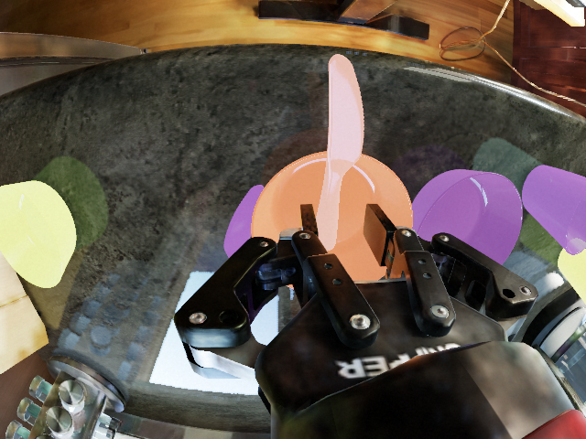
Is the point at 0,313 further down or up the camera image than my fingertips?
down
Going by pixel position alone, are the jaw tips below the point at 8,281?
no
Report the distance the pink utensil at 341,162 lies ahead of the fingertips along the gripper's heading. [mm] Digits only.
20
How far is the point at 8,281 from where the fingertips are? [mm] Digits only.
444
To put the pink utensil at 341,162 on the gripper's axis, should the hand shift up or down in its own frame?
up
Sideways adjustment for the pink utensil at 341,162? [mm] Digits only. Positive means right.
4
